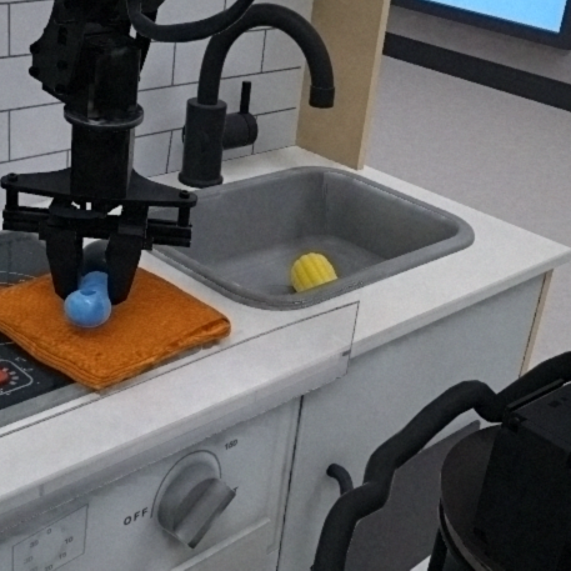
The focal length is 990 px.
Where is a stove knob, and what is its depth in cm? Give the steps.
Pixel: (199, 512)
Edge pixels: (168, 533), (215, 473)
Apparent size = sqrt((215 - 168)**2 + (533 - 473)**2) = 76 px
True size ~ 3.9 cm
Depth = focal length * true size / apparent size = 990 * 3.9 / 76 = 50.8 cm
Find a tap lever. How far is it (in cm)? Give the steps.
Pixel: (246, 94)
Edge pixels: (242, 85), (251, 144)
Apparent size = sqrt((251 - 242)**2 + (144 - 85)**2) = 60 px
True size ~ 4.8 cm
Depth = focal length * true size / apparent size = 990 * 4.8 / 60 = 79.2 cm
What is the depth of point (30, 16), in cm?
66.3
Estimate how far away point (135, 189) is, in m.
0.518
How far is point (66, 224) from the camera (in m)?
0.512
